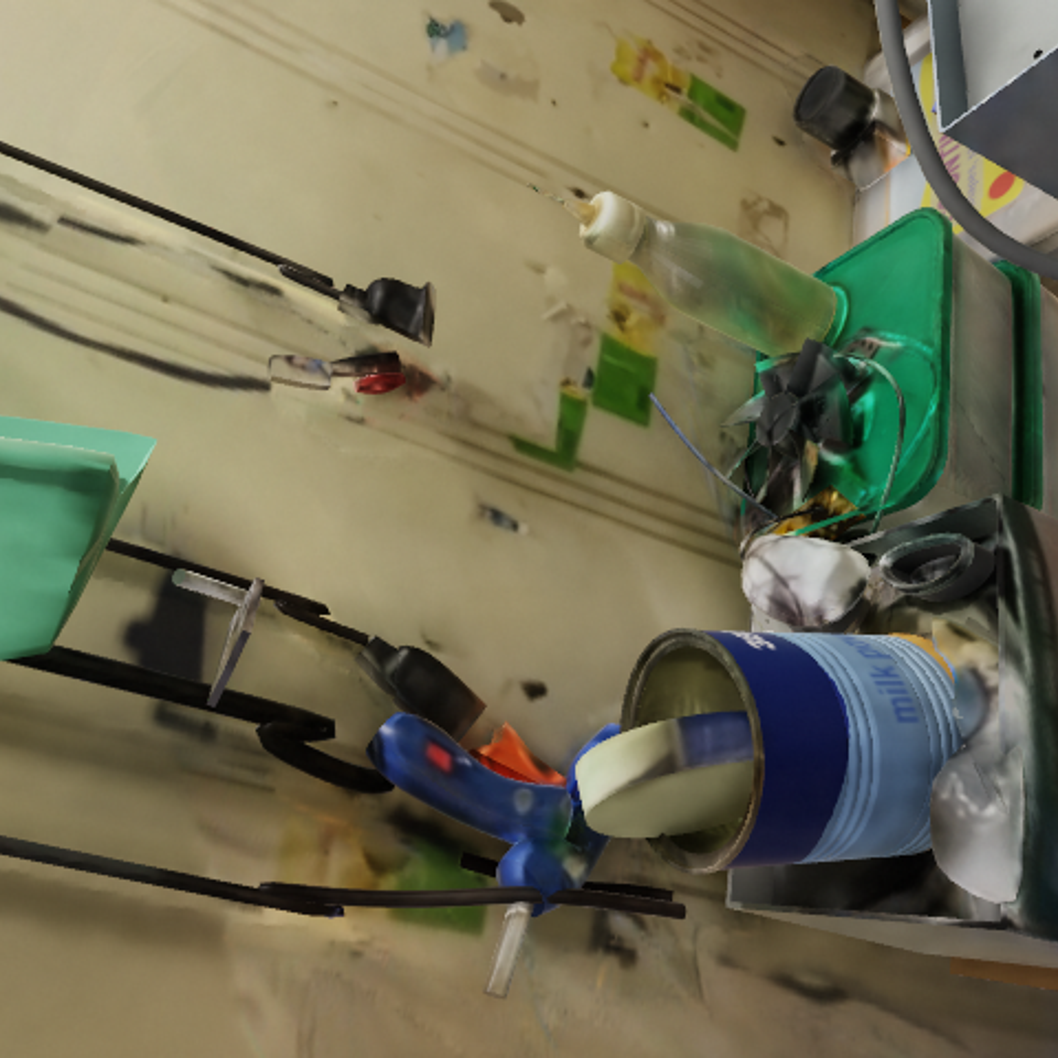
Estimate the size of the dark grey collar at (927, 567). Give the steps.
Physical size ~ 5.5 cm
Endpoints: (880, 567), (994, 567)
Apparent size = 994 - 880 = 114 px
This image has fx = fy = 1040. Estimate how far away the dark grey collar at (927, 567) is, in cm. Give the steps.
Depth = focal length * physical size / apparent size = 1040 * 5.5 / 114 = 50.2 cm
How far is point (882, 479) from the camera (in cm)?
54.4
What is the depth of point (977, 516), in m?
0.491
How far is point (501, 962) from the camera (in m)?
0.445
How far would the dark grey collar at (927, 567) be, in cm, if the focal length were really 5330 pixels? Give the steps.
Depth = focal length * physical size / apparent size = 5330 * 5.5 / 114 = 257.1 cm
